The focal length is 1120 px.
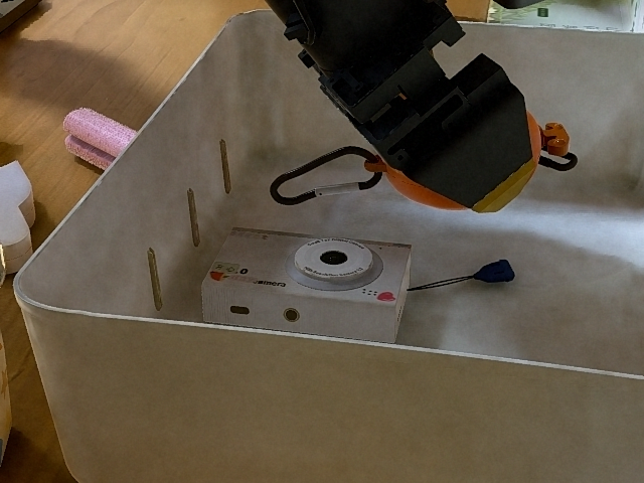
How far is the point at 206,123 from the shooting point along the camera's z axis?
0.58 metres

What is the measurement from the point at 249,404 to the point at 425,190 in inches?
7.66

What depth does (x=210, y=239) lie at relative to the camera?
0.58m

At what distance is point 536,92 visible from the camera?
2.059 ft

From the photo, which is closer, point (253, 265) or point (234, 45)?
point (253, 265)

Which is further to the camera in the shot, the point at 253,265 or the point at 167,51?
the point at 167,51

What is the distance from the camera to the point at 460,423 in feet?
1.17

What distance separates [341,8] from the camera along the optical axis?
47.4cm

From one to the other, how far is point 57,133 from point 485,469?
17.12 inches

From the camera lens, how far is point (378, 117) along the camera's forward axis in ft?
1.57

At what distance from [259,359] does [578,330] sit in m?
0.21

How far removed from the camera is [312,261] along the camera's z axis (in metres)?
0.52

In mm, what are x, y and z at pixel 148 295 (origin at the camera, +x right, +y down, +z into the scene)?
(-79, 24, 507)

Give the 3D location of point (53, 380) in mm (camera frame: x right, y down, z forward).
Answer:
(-93, 48, 386)

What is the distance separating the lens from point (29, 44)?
853mm

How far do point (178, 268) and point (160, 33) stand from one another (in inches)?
14.89

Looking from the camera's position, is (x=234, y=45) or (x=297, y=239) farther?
(x=234, y=45)
